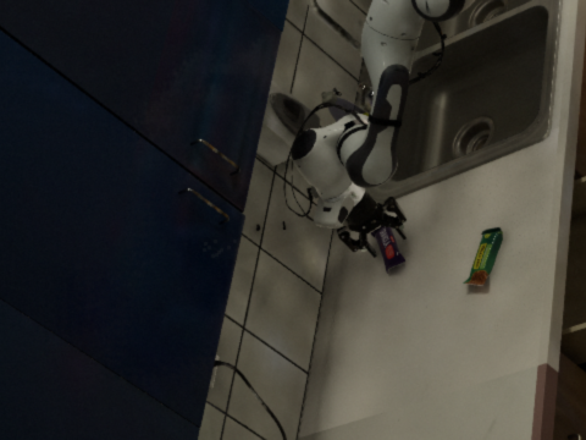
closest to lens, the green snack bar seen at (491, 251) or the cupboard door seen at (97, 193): The cupboard door
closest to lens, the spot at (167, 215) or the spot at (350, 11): The spot at (167, 215)
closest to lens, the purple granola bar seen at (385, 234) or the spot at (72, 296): The spot at (72, 296)
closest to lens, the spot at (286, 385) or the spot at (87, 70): The spot at (87, 70)
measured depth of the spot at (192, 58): 3.21 m
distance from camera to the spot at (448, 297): 3.60 m
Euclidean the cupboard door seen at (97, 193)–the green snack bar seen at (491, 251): 0.95 m
